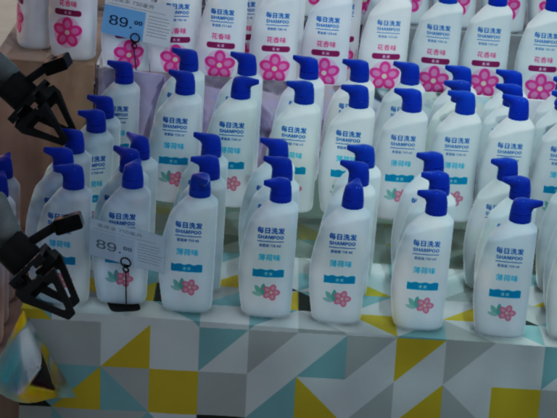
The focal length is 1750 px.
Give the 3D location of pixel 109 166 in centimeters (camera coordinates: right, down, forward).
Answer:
(-30.9, -7.7, 319.3)

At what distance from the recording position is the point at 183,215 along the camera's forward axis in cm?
289.6

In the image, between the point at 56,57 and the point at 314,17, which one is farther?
the point at 314,17

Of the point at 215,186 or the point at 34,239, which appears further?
the point at 215,186

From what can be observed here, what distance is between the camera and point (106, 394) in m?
2.98

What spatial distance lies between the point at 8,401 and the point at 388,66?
3.154 feet

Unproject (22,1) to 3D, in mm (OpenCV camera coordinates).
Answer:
(-500, -404, 3416)

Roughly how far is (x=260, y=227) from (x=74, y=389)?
1.405ft

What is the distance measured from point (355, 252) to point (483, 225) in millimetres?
299

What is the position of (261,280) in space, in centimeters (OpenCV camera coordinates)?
(-2.9, 12.0, 293.3)

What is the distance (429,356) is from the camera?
2.94 meters

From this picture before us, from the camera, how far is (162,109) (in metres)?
3.15

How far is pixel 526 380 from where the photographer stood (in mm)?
2950

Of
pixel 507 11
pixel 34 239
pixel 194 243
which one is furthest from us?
pixel 507 11

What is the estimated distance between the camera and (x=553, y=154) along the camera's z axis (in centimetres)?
314.0

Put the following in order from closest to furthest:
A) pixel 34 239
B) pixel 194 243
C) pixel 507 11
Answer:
pixel 34 239, pixel 194 243, pixel 507 11

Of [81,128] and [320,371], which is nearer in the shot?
[320,371]

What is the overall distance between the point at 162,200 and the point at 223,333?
36.8 cm

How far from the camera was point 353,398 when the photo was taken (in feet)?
9.75

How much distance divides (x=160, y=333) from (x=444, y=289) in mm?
481

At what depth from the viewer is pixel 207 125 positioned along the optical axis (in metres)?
3.40

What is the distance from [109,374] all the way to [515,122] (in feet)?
2.79

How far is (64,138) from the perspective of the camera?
3028 mm
